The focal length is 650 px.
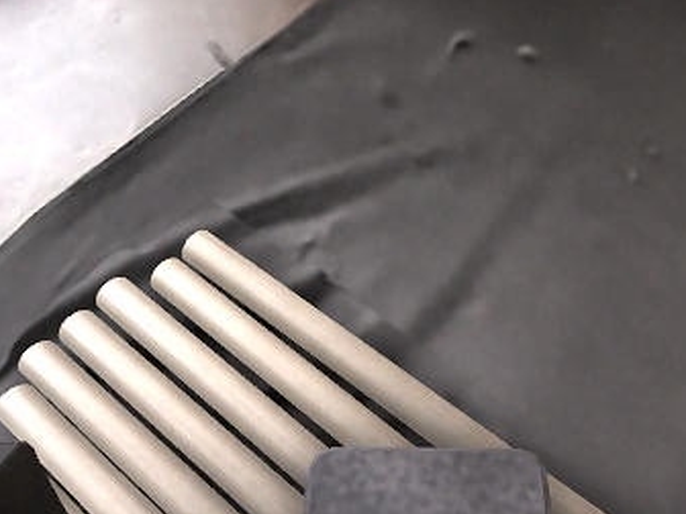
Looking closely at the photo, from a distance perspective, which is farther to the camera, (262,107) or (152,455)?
(262,107)

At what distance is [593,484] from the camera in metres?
0.186

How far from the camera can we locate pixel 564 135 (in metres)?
0.255

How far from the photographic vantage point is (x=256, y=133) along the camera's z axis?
0.879ft

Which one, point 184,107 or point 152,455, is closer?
point 152,455

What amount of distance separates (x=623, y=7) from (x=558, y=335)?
17.0 centimetres

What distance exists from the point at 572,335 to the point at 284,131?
13.7cm

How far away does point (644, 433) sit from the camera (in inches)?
7.55

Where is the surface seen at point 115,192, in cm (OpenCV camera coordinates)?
(-8.7, -2.4, 25.8)

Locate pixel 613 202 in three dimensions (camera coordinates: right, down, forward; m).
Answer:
(0.100, -0.020, 0.236)

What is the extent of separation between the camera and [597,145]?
0.823ft

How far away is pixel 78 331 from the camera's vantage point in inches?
8.31

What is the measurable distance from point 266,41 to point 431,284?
0.468 feet

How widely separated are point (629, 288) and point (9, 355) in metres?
0.210

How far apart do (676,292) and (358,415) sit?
0.384 feet

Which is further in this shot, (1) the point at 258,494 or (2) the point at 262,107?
(2) the point at 262,107

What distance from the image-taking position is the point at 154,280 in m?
0.221

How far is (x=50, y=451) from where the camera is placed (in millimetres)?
192

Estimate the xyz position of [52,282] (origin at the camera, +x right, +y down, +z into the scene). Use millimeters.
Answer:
(-102, 9, 239)

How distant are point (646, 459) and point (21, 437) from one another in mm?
184

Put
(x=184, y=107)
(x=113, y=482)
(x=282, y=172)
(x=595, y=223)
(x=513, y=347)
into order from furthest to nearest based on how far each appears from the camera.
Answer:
(x=184, y=107), (x=282, y=172), (x=595, y=223), (x=513, y=347), (x=113, y=482)

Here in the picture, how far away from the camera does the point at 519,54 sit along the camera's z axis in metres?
0.280

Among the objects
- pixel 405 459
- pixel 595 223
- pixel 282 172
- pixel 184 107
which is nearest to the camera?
pixel 405 459
